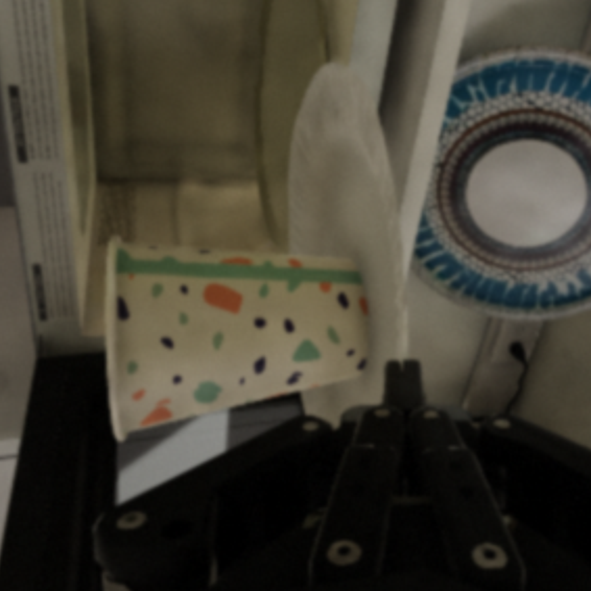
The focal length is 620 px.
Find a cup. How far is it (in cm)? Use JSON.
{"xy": [163, 297], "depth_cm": 25.2}
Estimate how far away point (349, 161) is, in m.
0.305
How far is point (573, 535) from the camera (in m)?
0.142
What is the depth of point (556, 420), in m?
1.156
